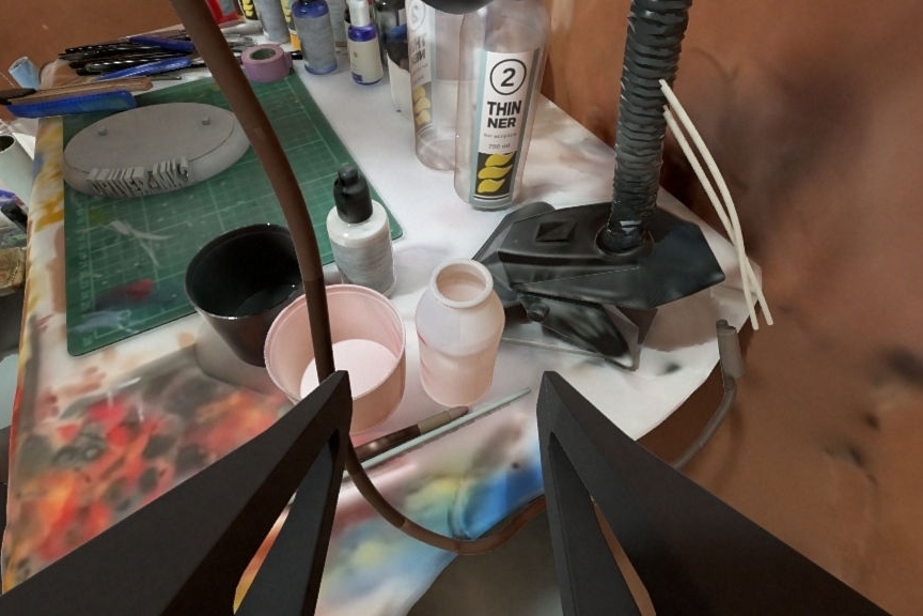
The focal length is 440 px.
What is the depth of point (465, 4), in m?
0.145
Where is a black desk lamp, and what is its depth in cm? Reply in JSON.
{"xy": [609, 256], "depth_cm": 20.4}
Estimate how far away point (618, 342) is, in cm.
23.0
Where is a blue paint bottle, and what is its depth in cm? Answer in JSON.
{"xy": [308, 34], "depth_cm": 41.3}
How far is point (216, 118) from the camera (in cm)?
37.5
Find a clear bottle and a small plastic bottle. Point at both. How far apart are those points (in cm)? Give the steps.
Clear bottle: at (501, 77), depth: about 24.2 cm
Small plastic bottle: at (474, 322), depth: about 17.9 cm
Difference in the image plane: about 13.6 cm
Depth difference = 24.2 - 17.9 = 6.3 cm
Total distance = sqrt(difference in the image plane^2 + depth difference^2) = sqrt(13.6^2 + 6.3^2) = 15.0 cm
